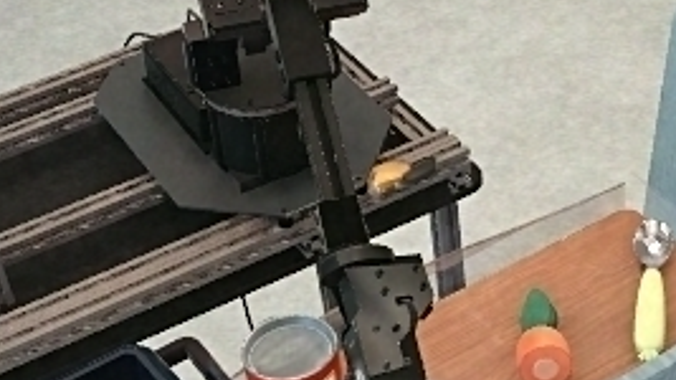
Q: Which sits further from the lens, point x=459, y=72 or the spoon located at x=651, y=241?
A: Point x=459, y=72
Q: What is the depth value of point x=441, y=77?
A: 2.74 m
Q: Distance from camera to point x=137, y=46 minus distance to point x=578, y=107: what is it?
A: -1.08 m
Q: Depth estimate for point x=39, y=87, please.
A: 1.51 m
